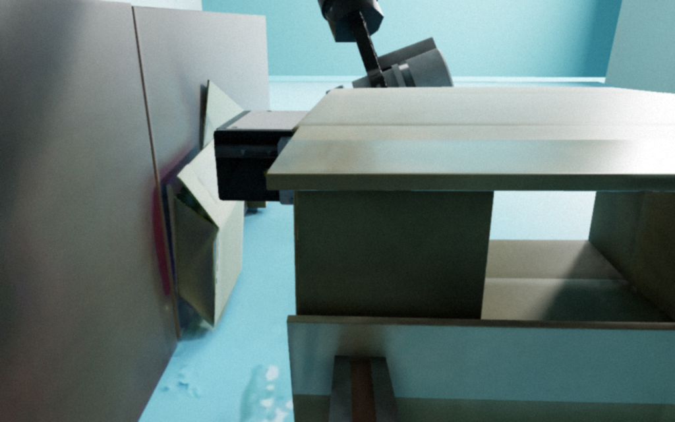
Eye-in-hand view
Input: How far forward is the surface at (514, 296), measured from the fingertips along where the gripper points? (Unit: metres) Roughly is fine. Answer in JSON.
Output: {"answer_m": 0.09}
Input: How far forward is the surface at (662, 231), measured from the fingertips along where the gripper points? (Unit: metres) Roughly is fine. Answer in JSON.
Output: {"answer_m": 0.09}
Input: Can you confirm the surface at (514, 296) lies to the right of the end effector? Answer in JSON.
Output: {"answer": true}
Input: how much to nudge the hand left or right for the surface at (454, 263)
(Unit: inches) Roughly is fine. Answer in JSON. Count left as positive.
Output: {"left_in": -1}
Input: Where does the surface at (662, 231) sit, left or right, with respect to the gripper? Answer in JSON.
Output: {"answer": "right"}
